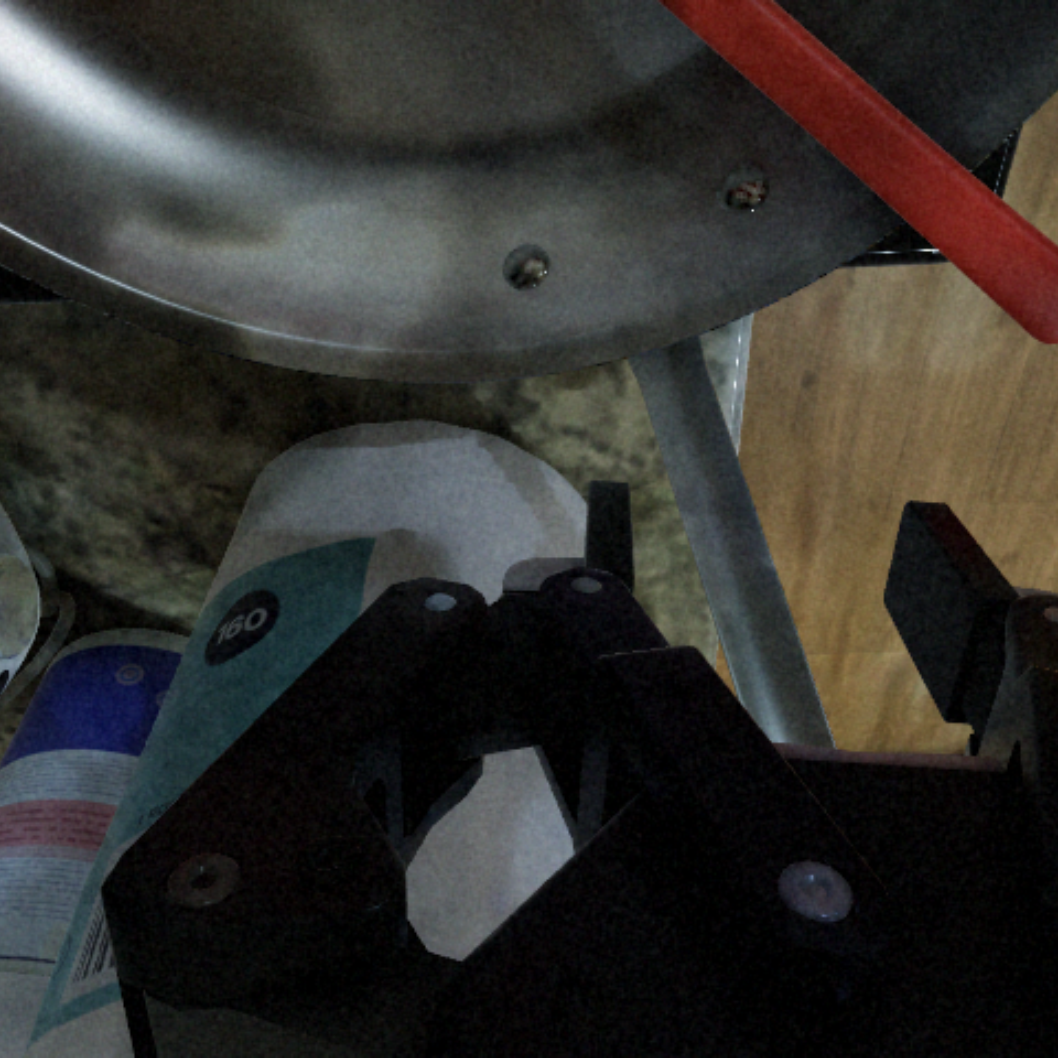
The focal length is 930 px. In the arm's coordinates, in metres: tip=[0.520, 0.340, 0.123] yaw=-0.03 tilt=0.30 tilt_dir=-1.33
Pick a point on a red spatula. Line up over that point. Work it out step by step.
Red spatula: pixel (838, 104)
Spot straight below the gripper: (684, 248)
Error right in the image ≈ 0.018 m
Error up in the image ≈ 0.055 m
Image right, in the arm's axes = (cos(yaw), sin(yaw)) = (cos(-0.03), sin(-0.03)) = (1.000, -0.030)
Image up, in the arm's axes = (-sin(yaw), cos(yaw)) = (0.030, 1.000)
Move = error right × image right + error up × image up = 0.018 × (1.000, -0.030) + 0.055 × (0.030, 1.000) = (0.020, 0.054) m
Goal = tip + move = (0.520, 0.340) + (0.020, 0.054) = (0.540, 0.394) m
Length of the move = √(0.020² + 0.054²) = 0.058 m
Lined up before moving (within 0.02 m)? 0.058 ≥ 0.02, so no
